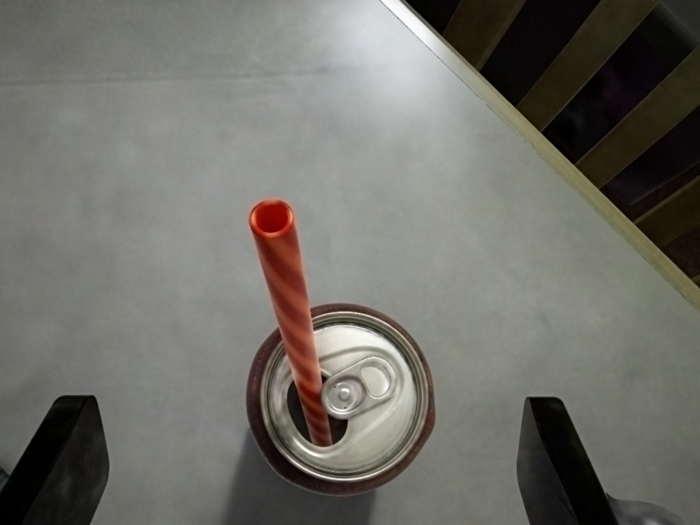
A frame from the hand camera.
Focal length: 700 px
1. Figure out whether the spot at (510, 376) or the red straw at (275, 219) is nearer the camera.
The red straw at (275, 219)
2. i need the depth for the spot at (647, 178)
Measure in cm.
110.2 centimeters
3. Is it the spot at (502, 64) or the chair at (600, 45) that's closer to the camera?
The chair at (600, 45)
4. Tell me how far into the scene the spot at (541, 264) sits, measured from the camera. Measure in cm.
37.2 centimeters
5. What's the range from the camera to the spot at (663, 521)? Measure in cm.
11.2 centimeters
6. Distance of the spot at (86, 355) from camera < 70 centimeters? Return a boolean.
True
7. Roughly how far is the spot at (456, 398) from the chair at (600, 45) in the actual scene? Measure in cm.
24.1 centimeters
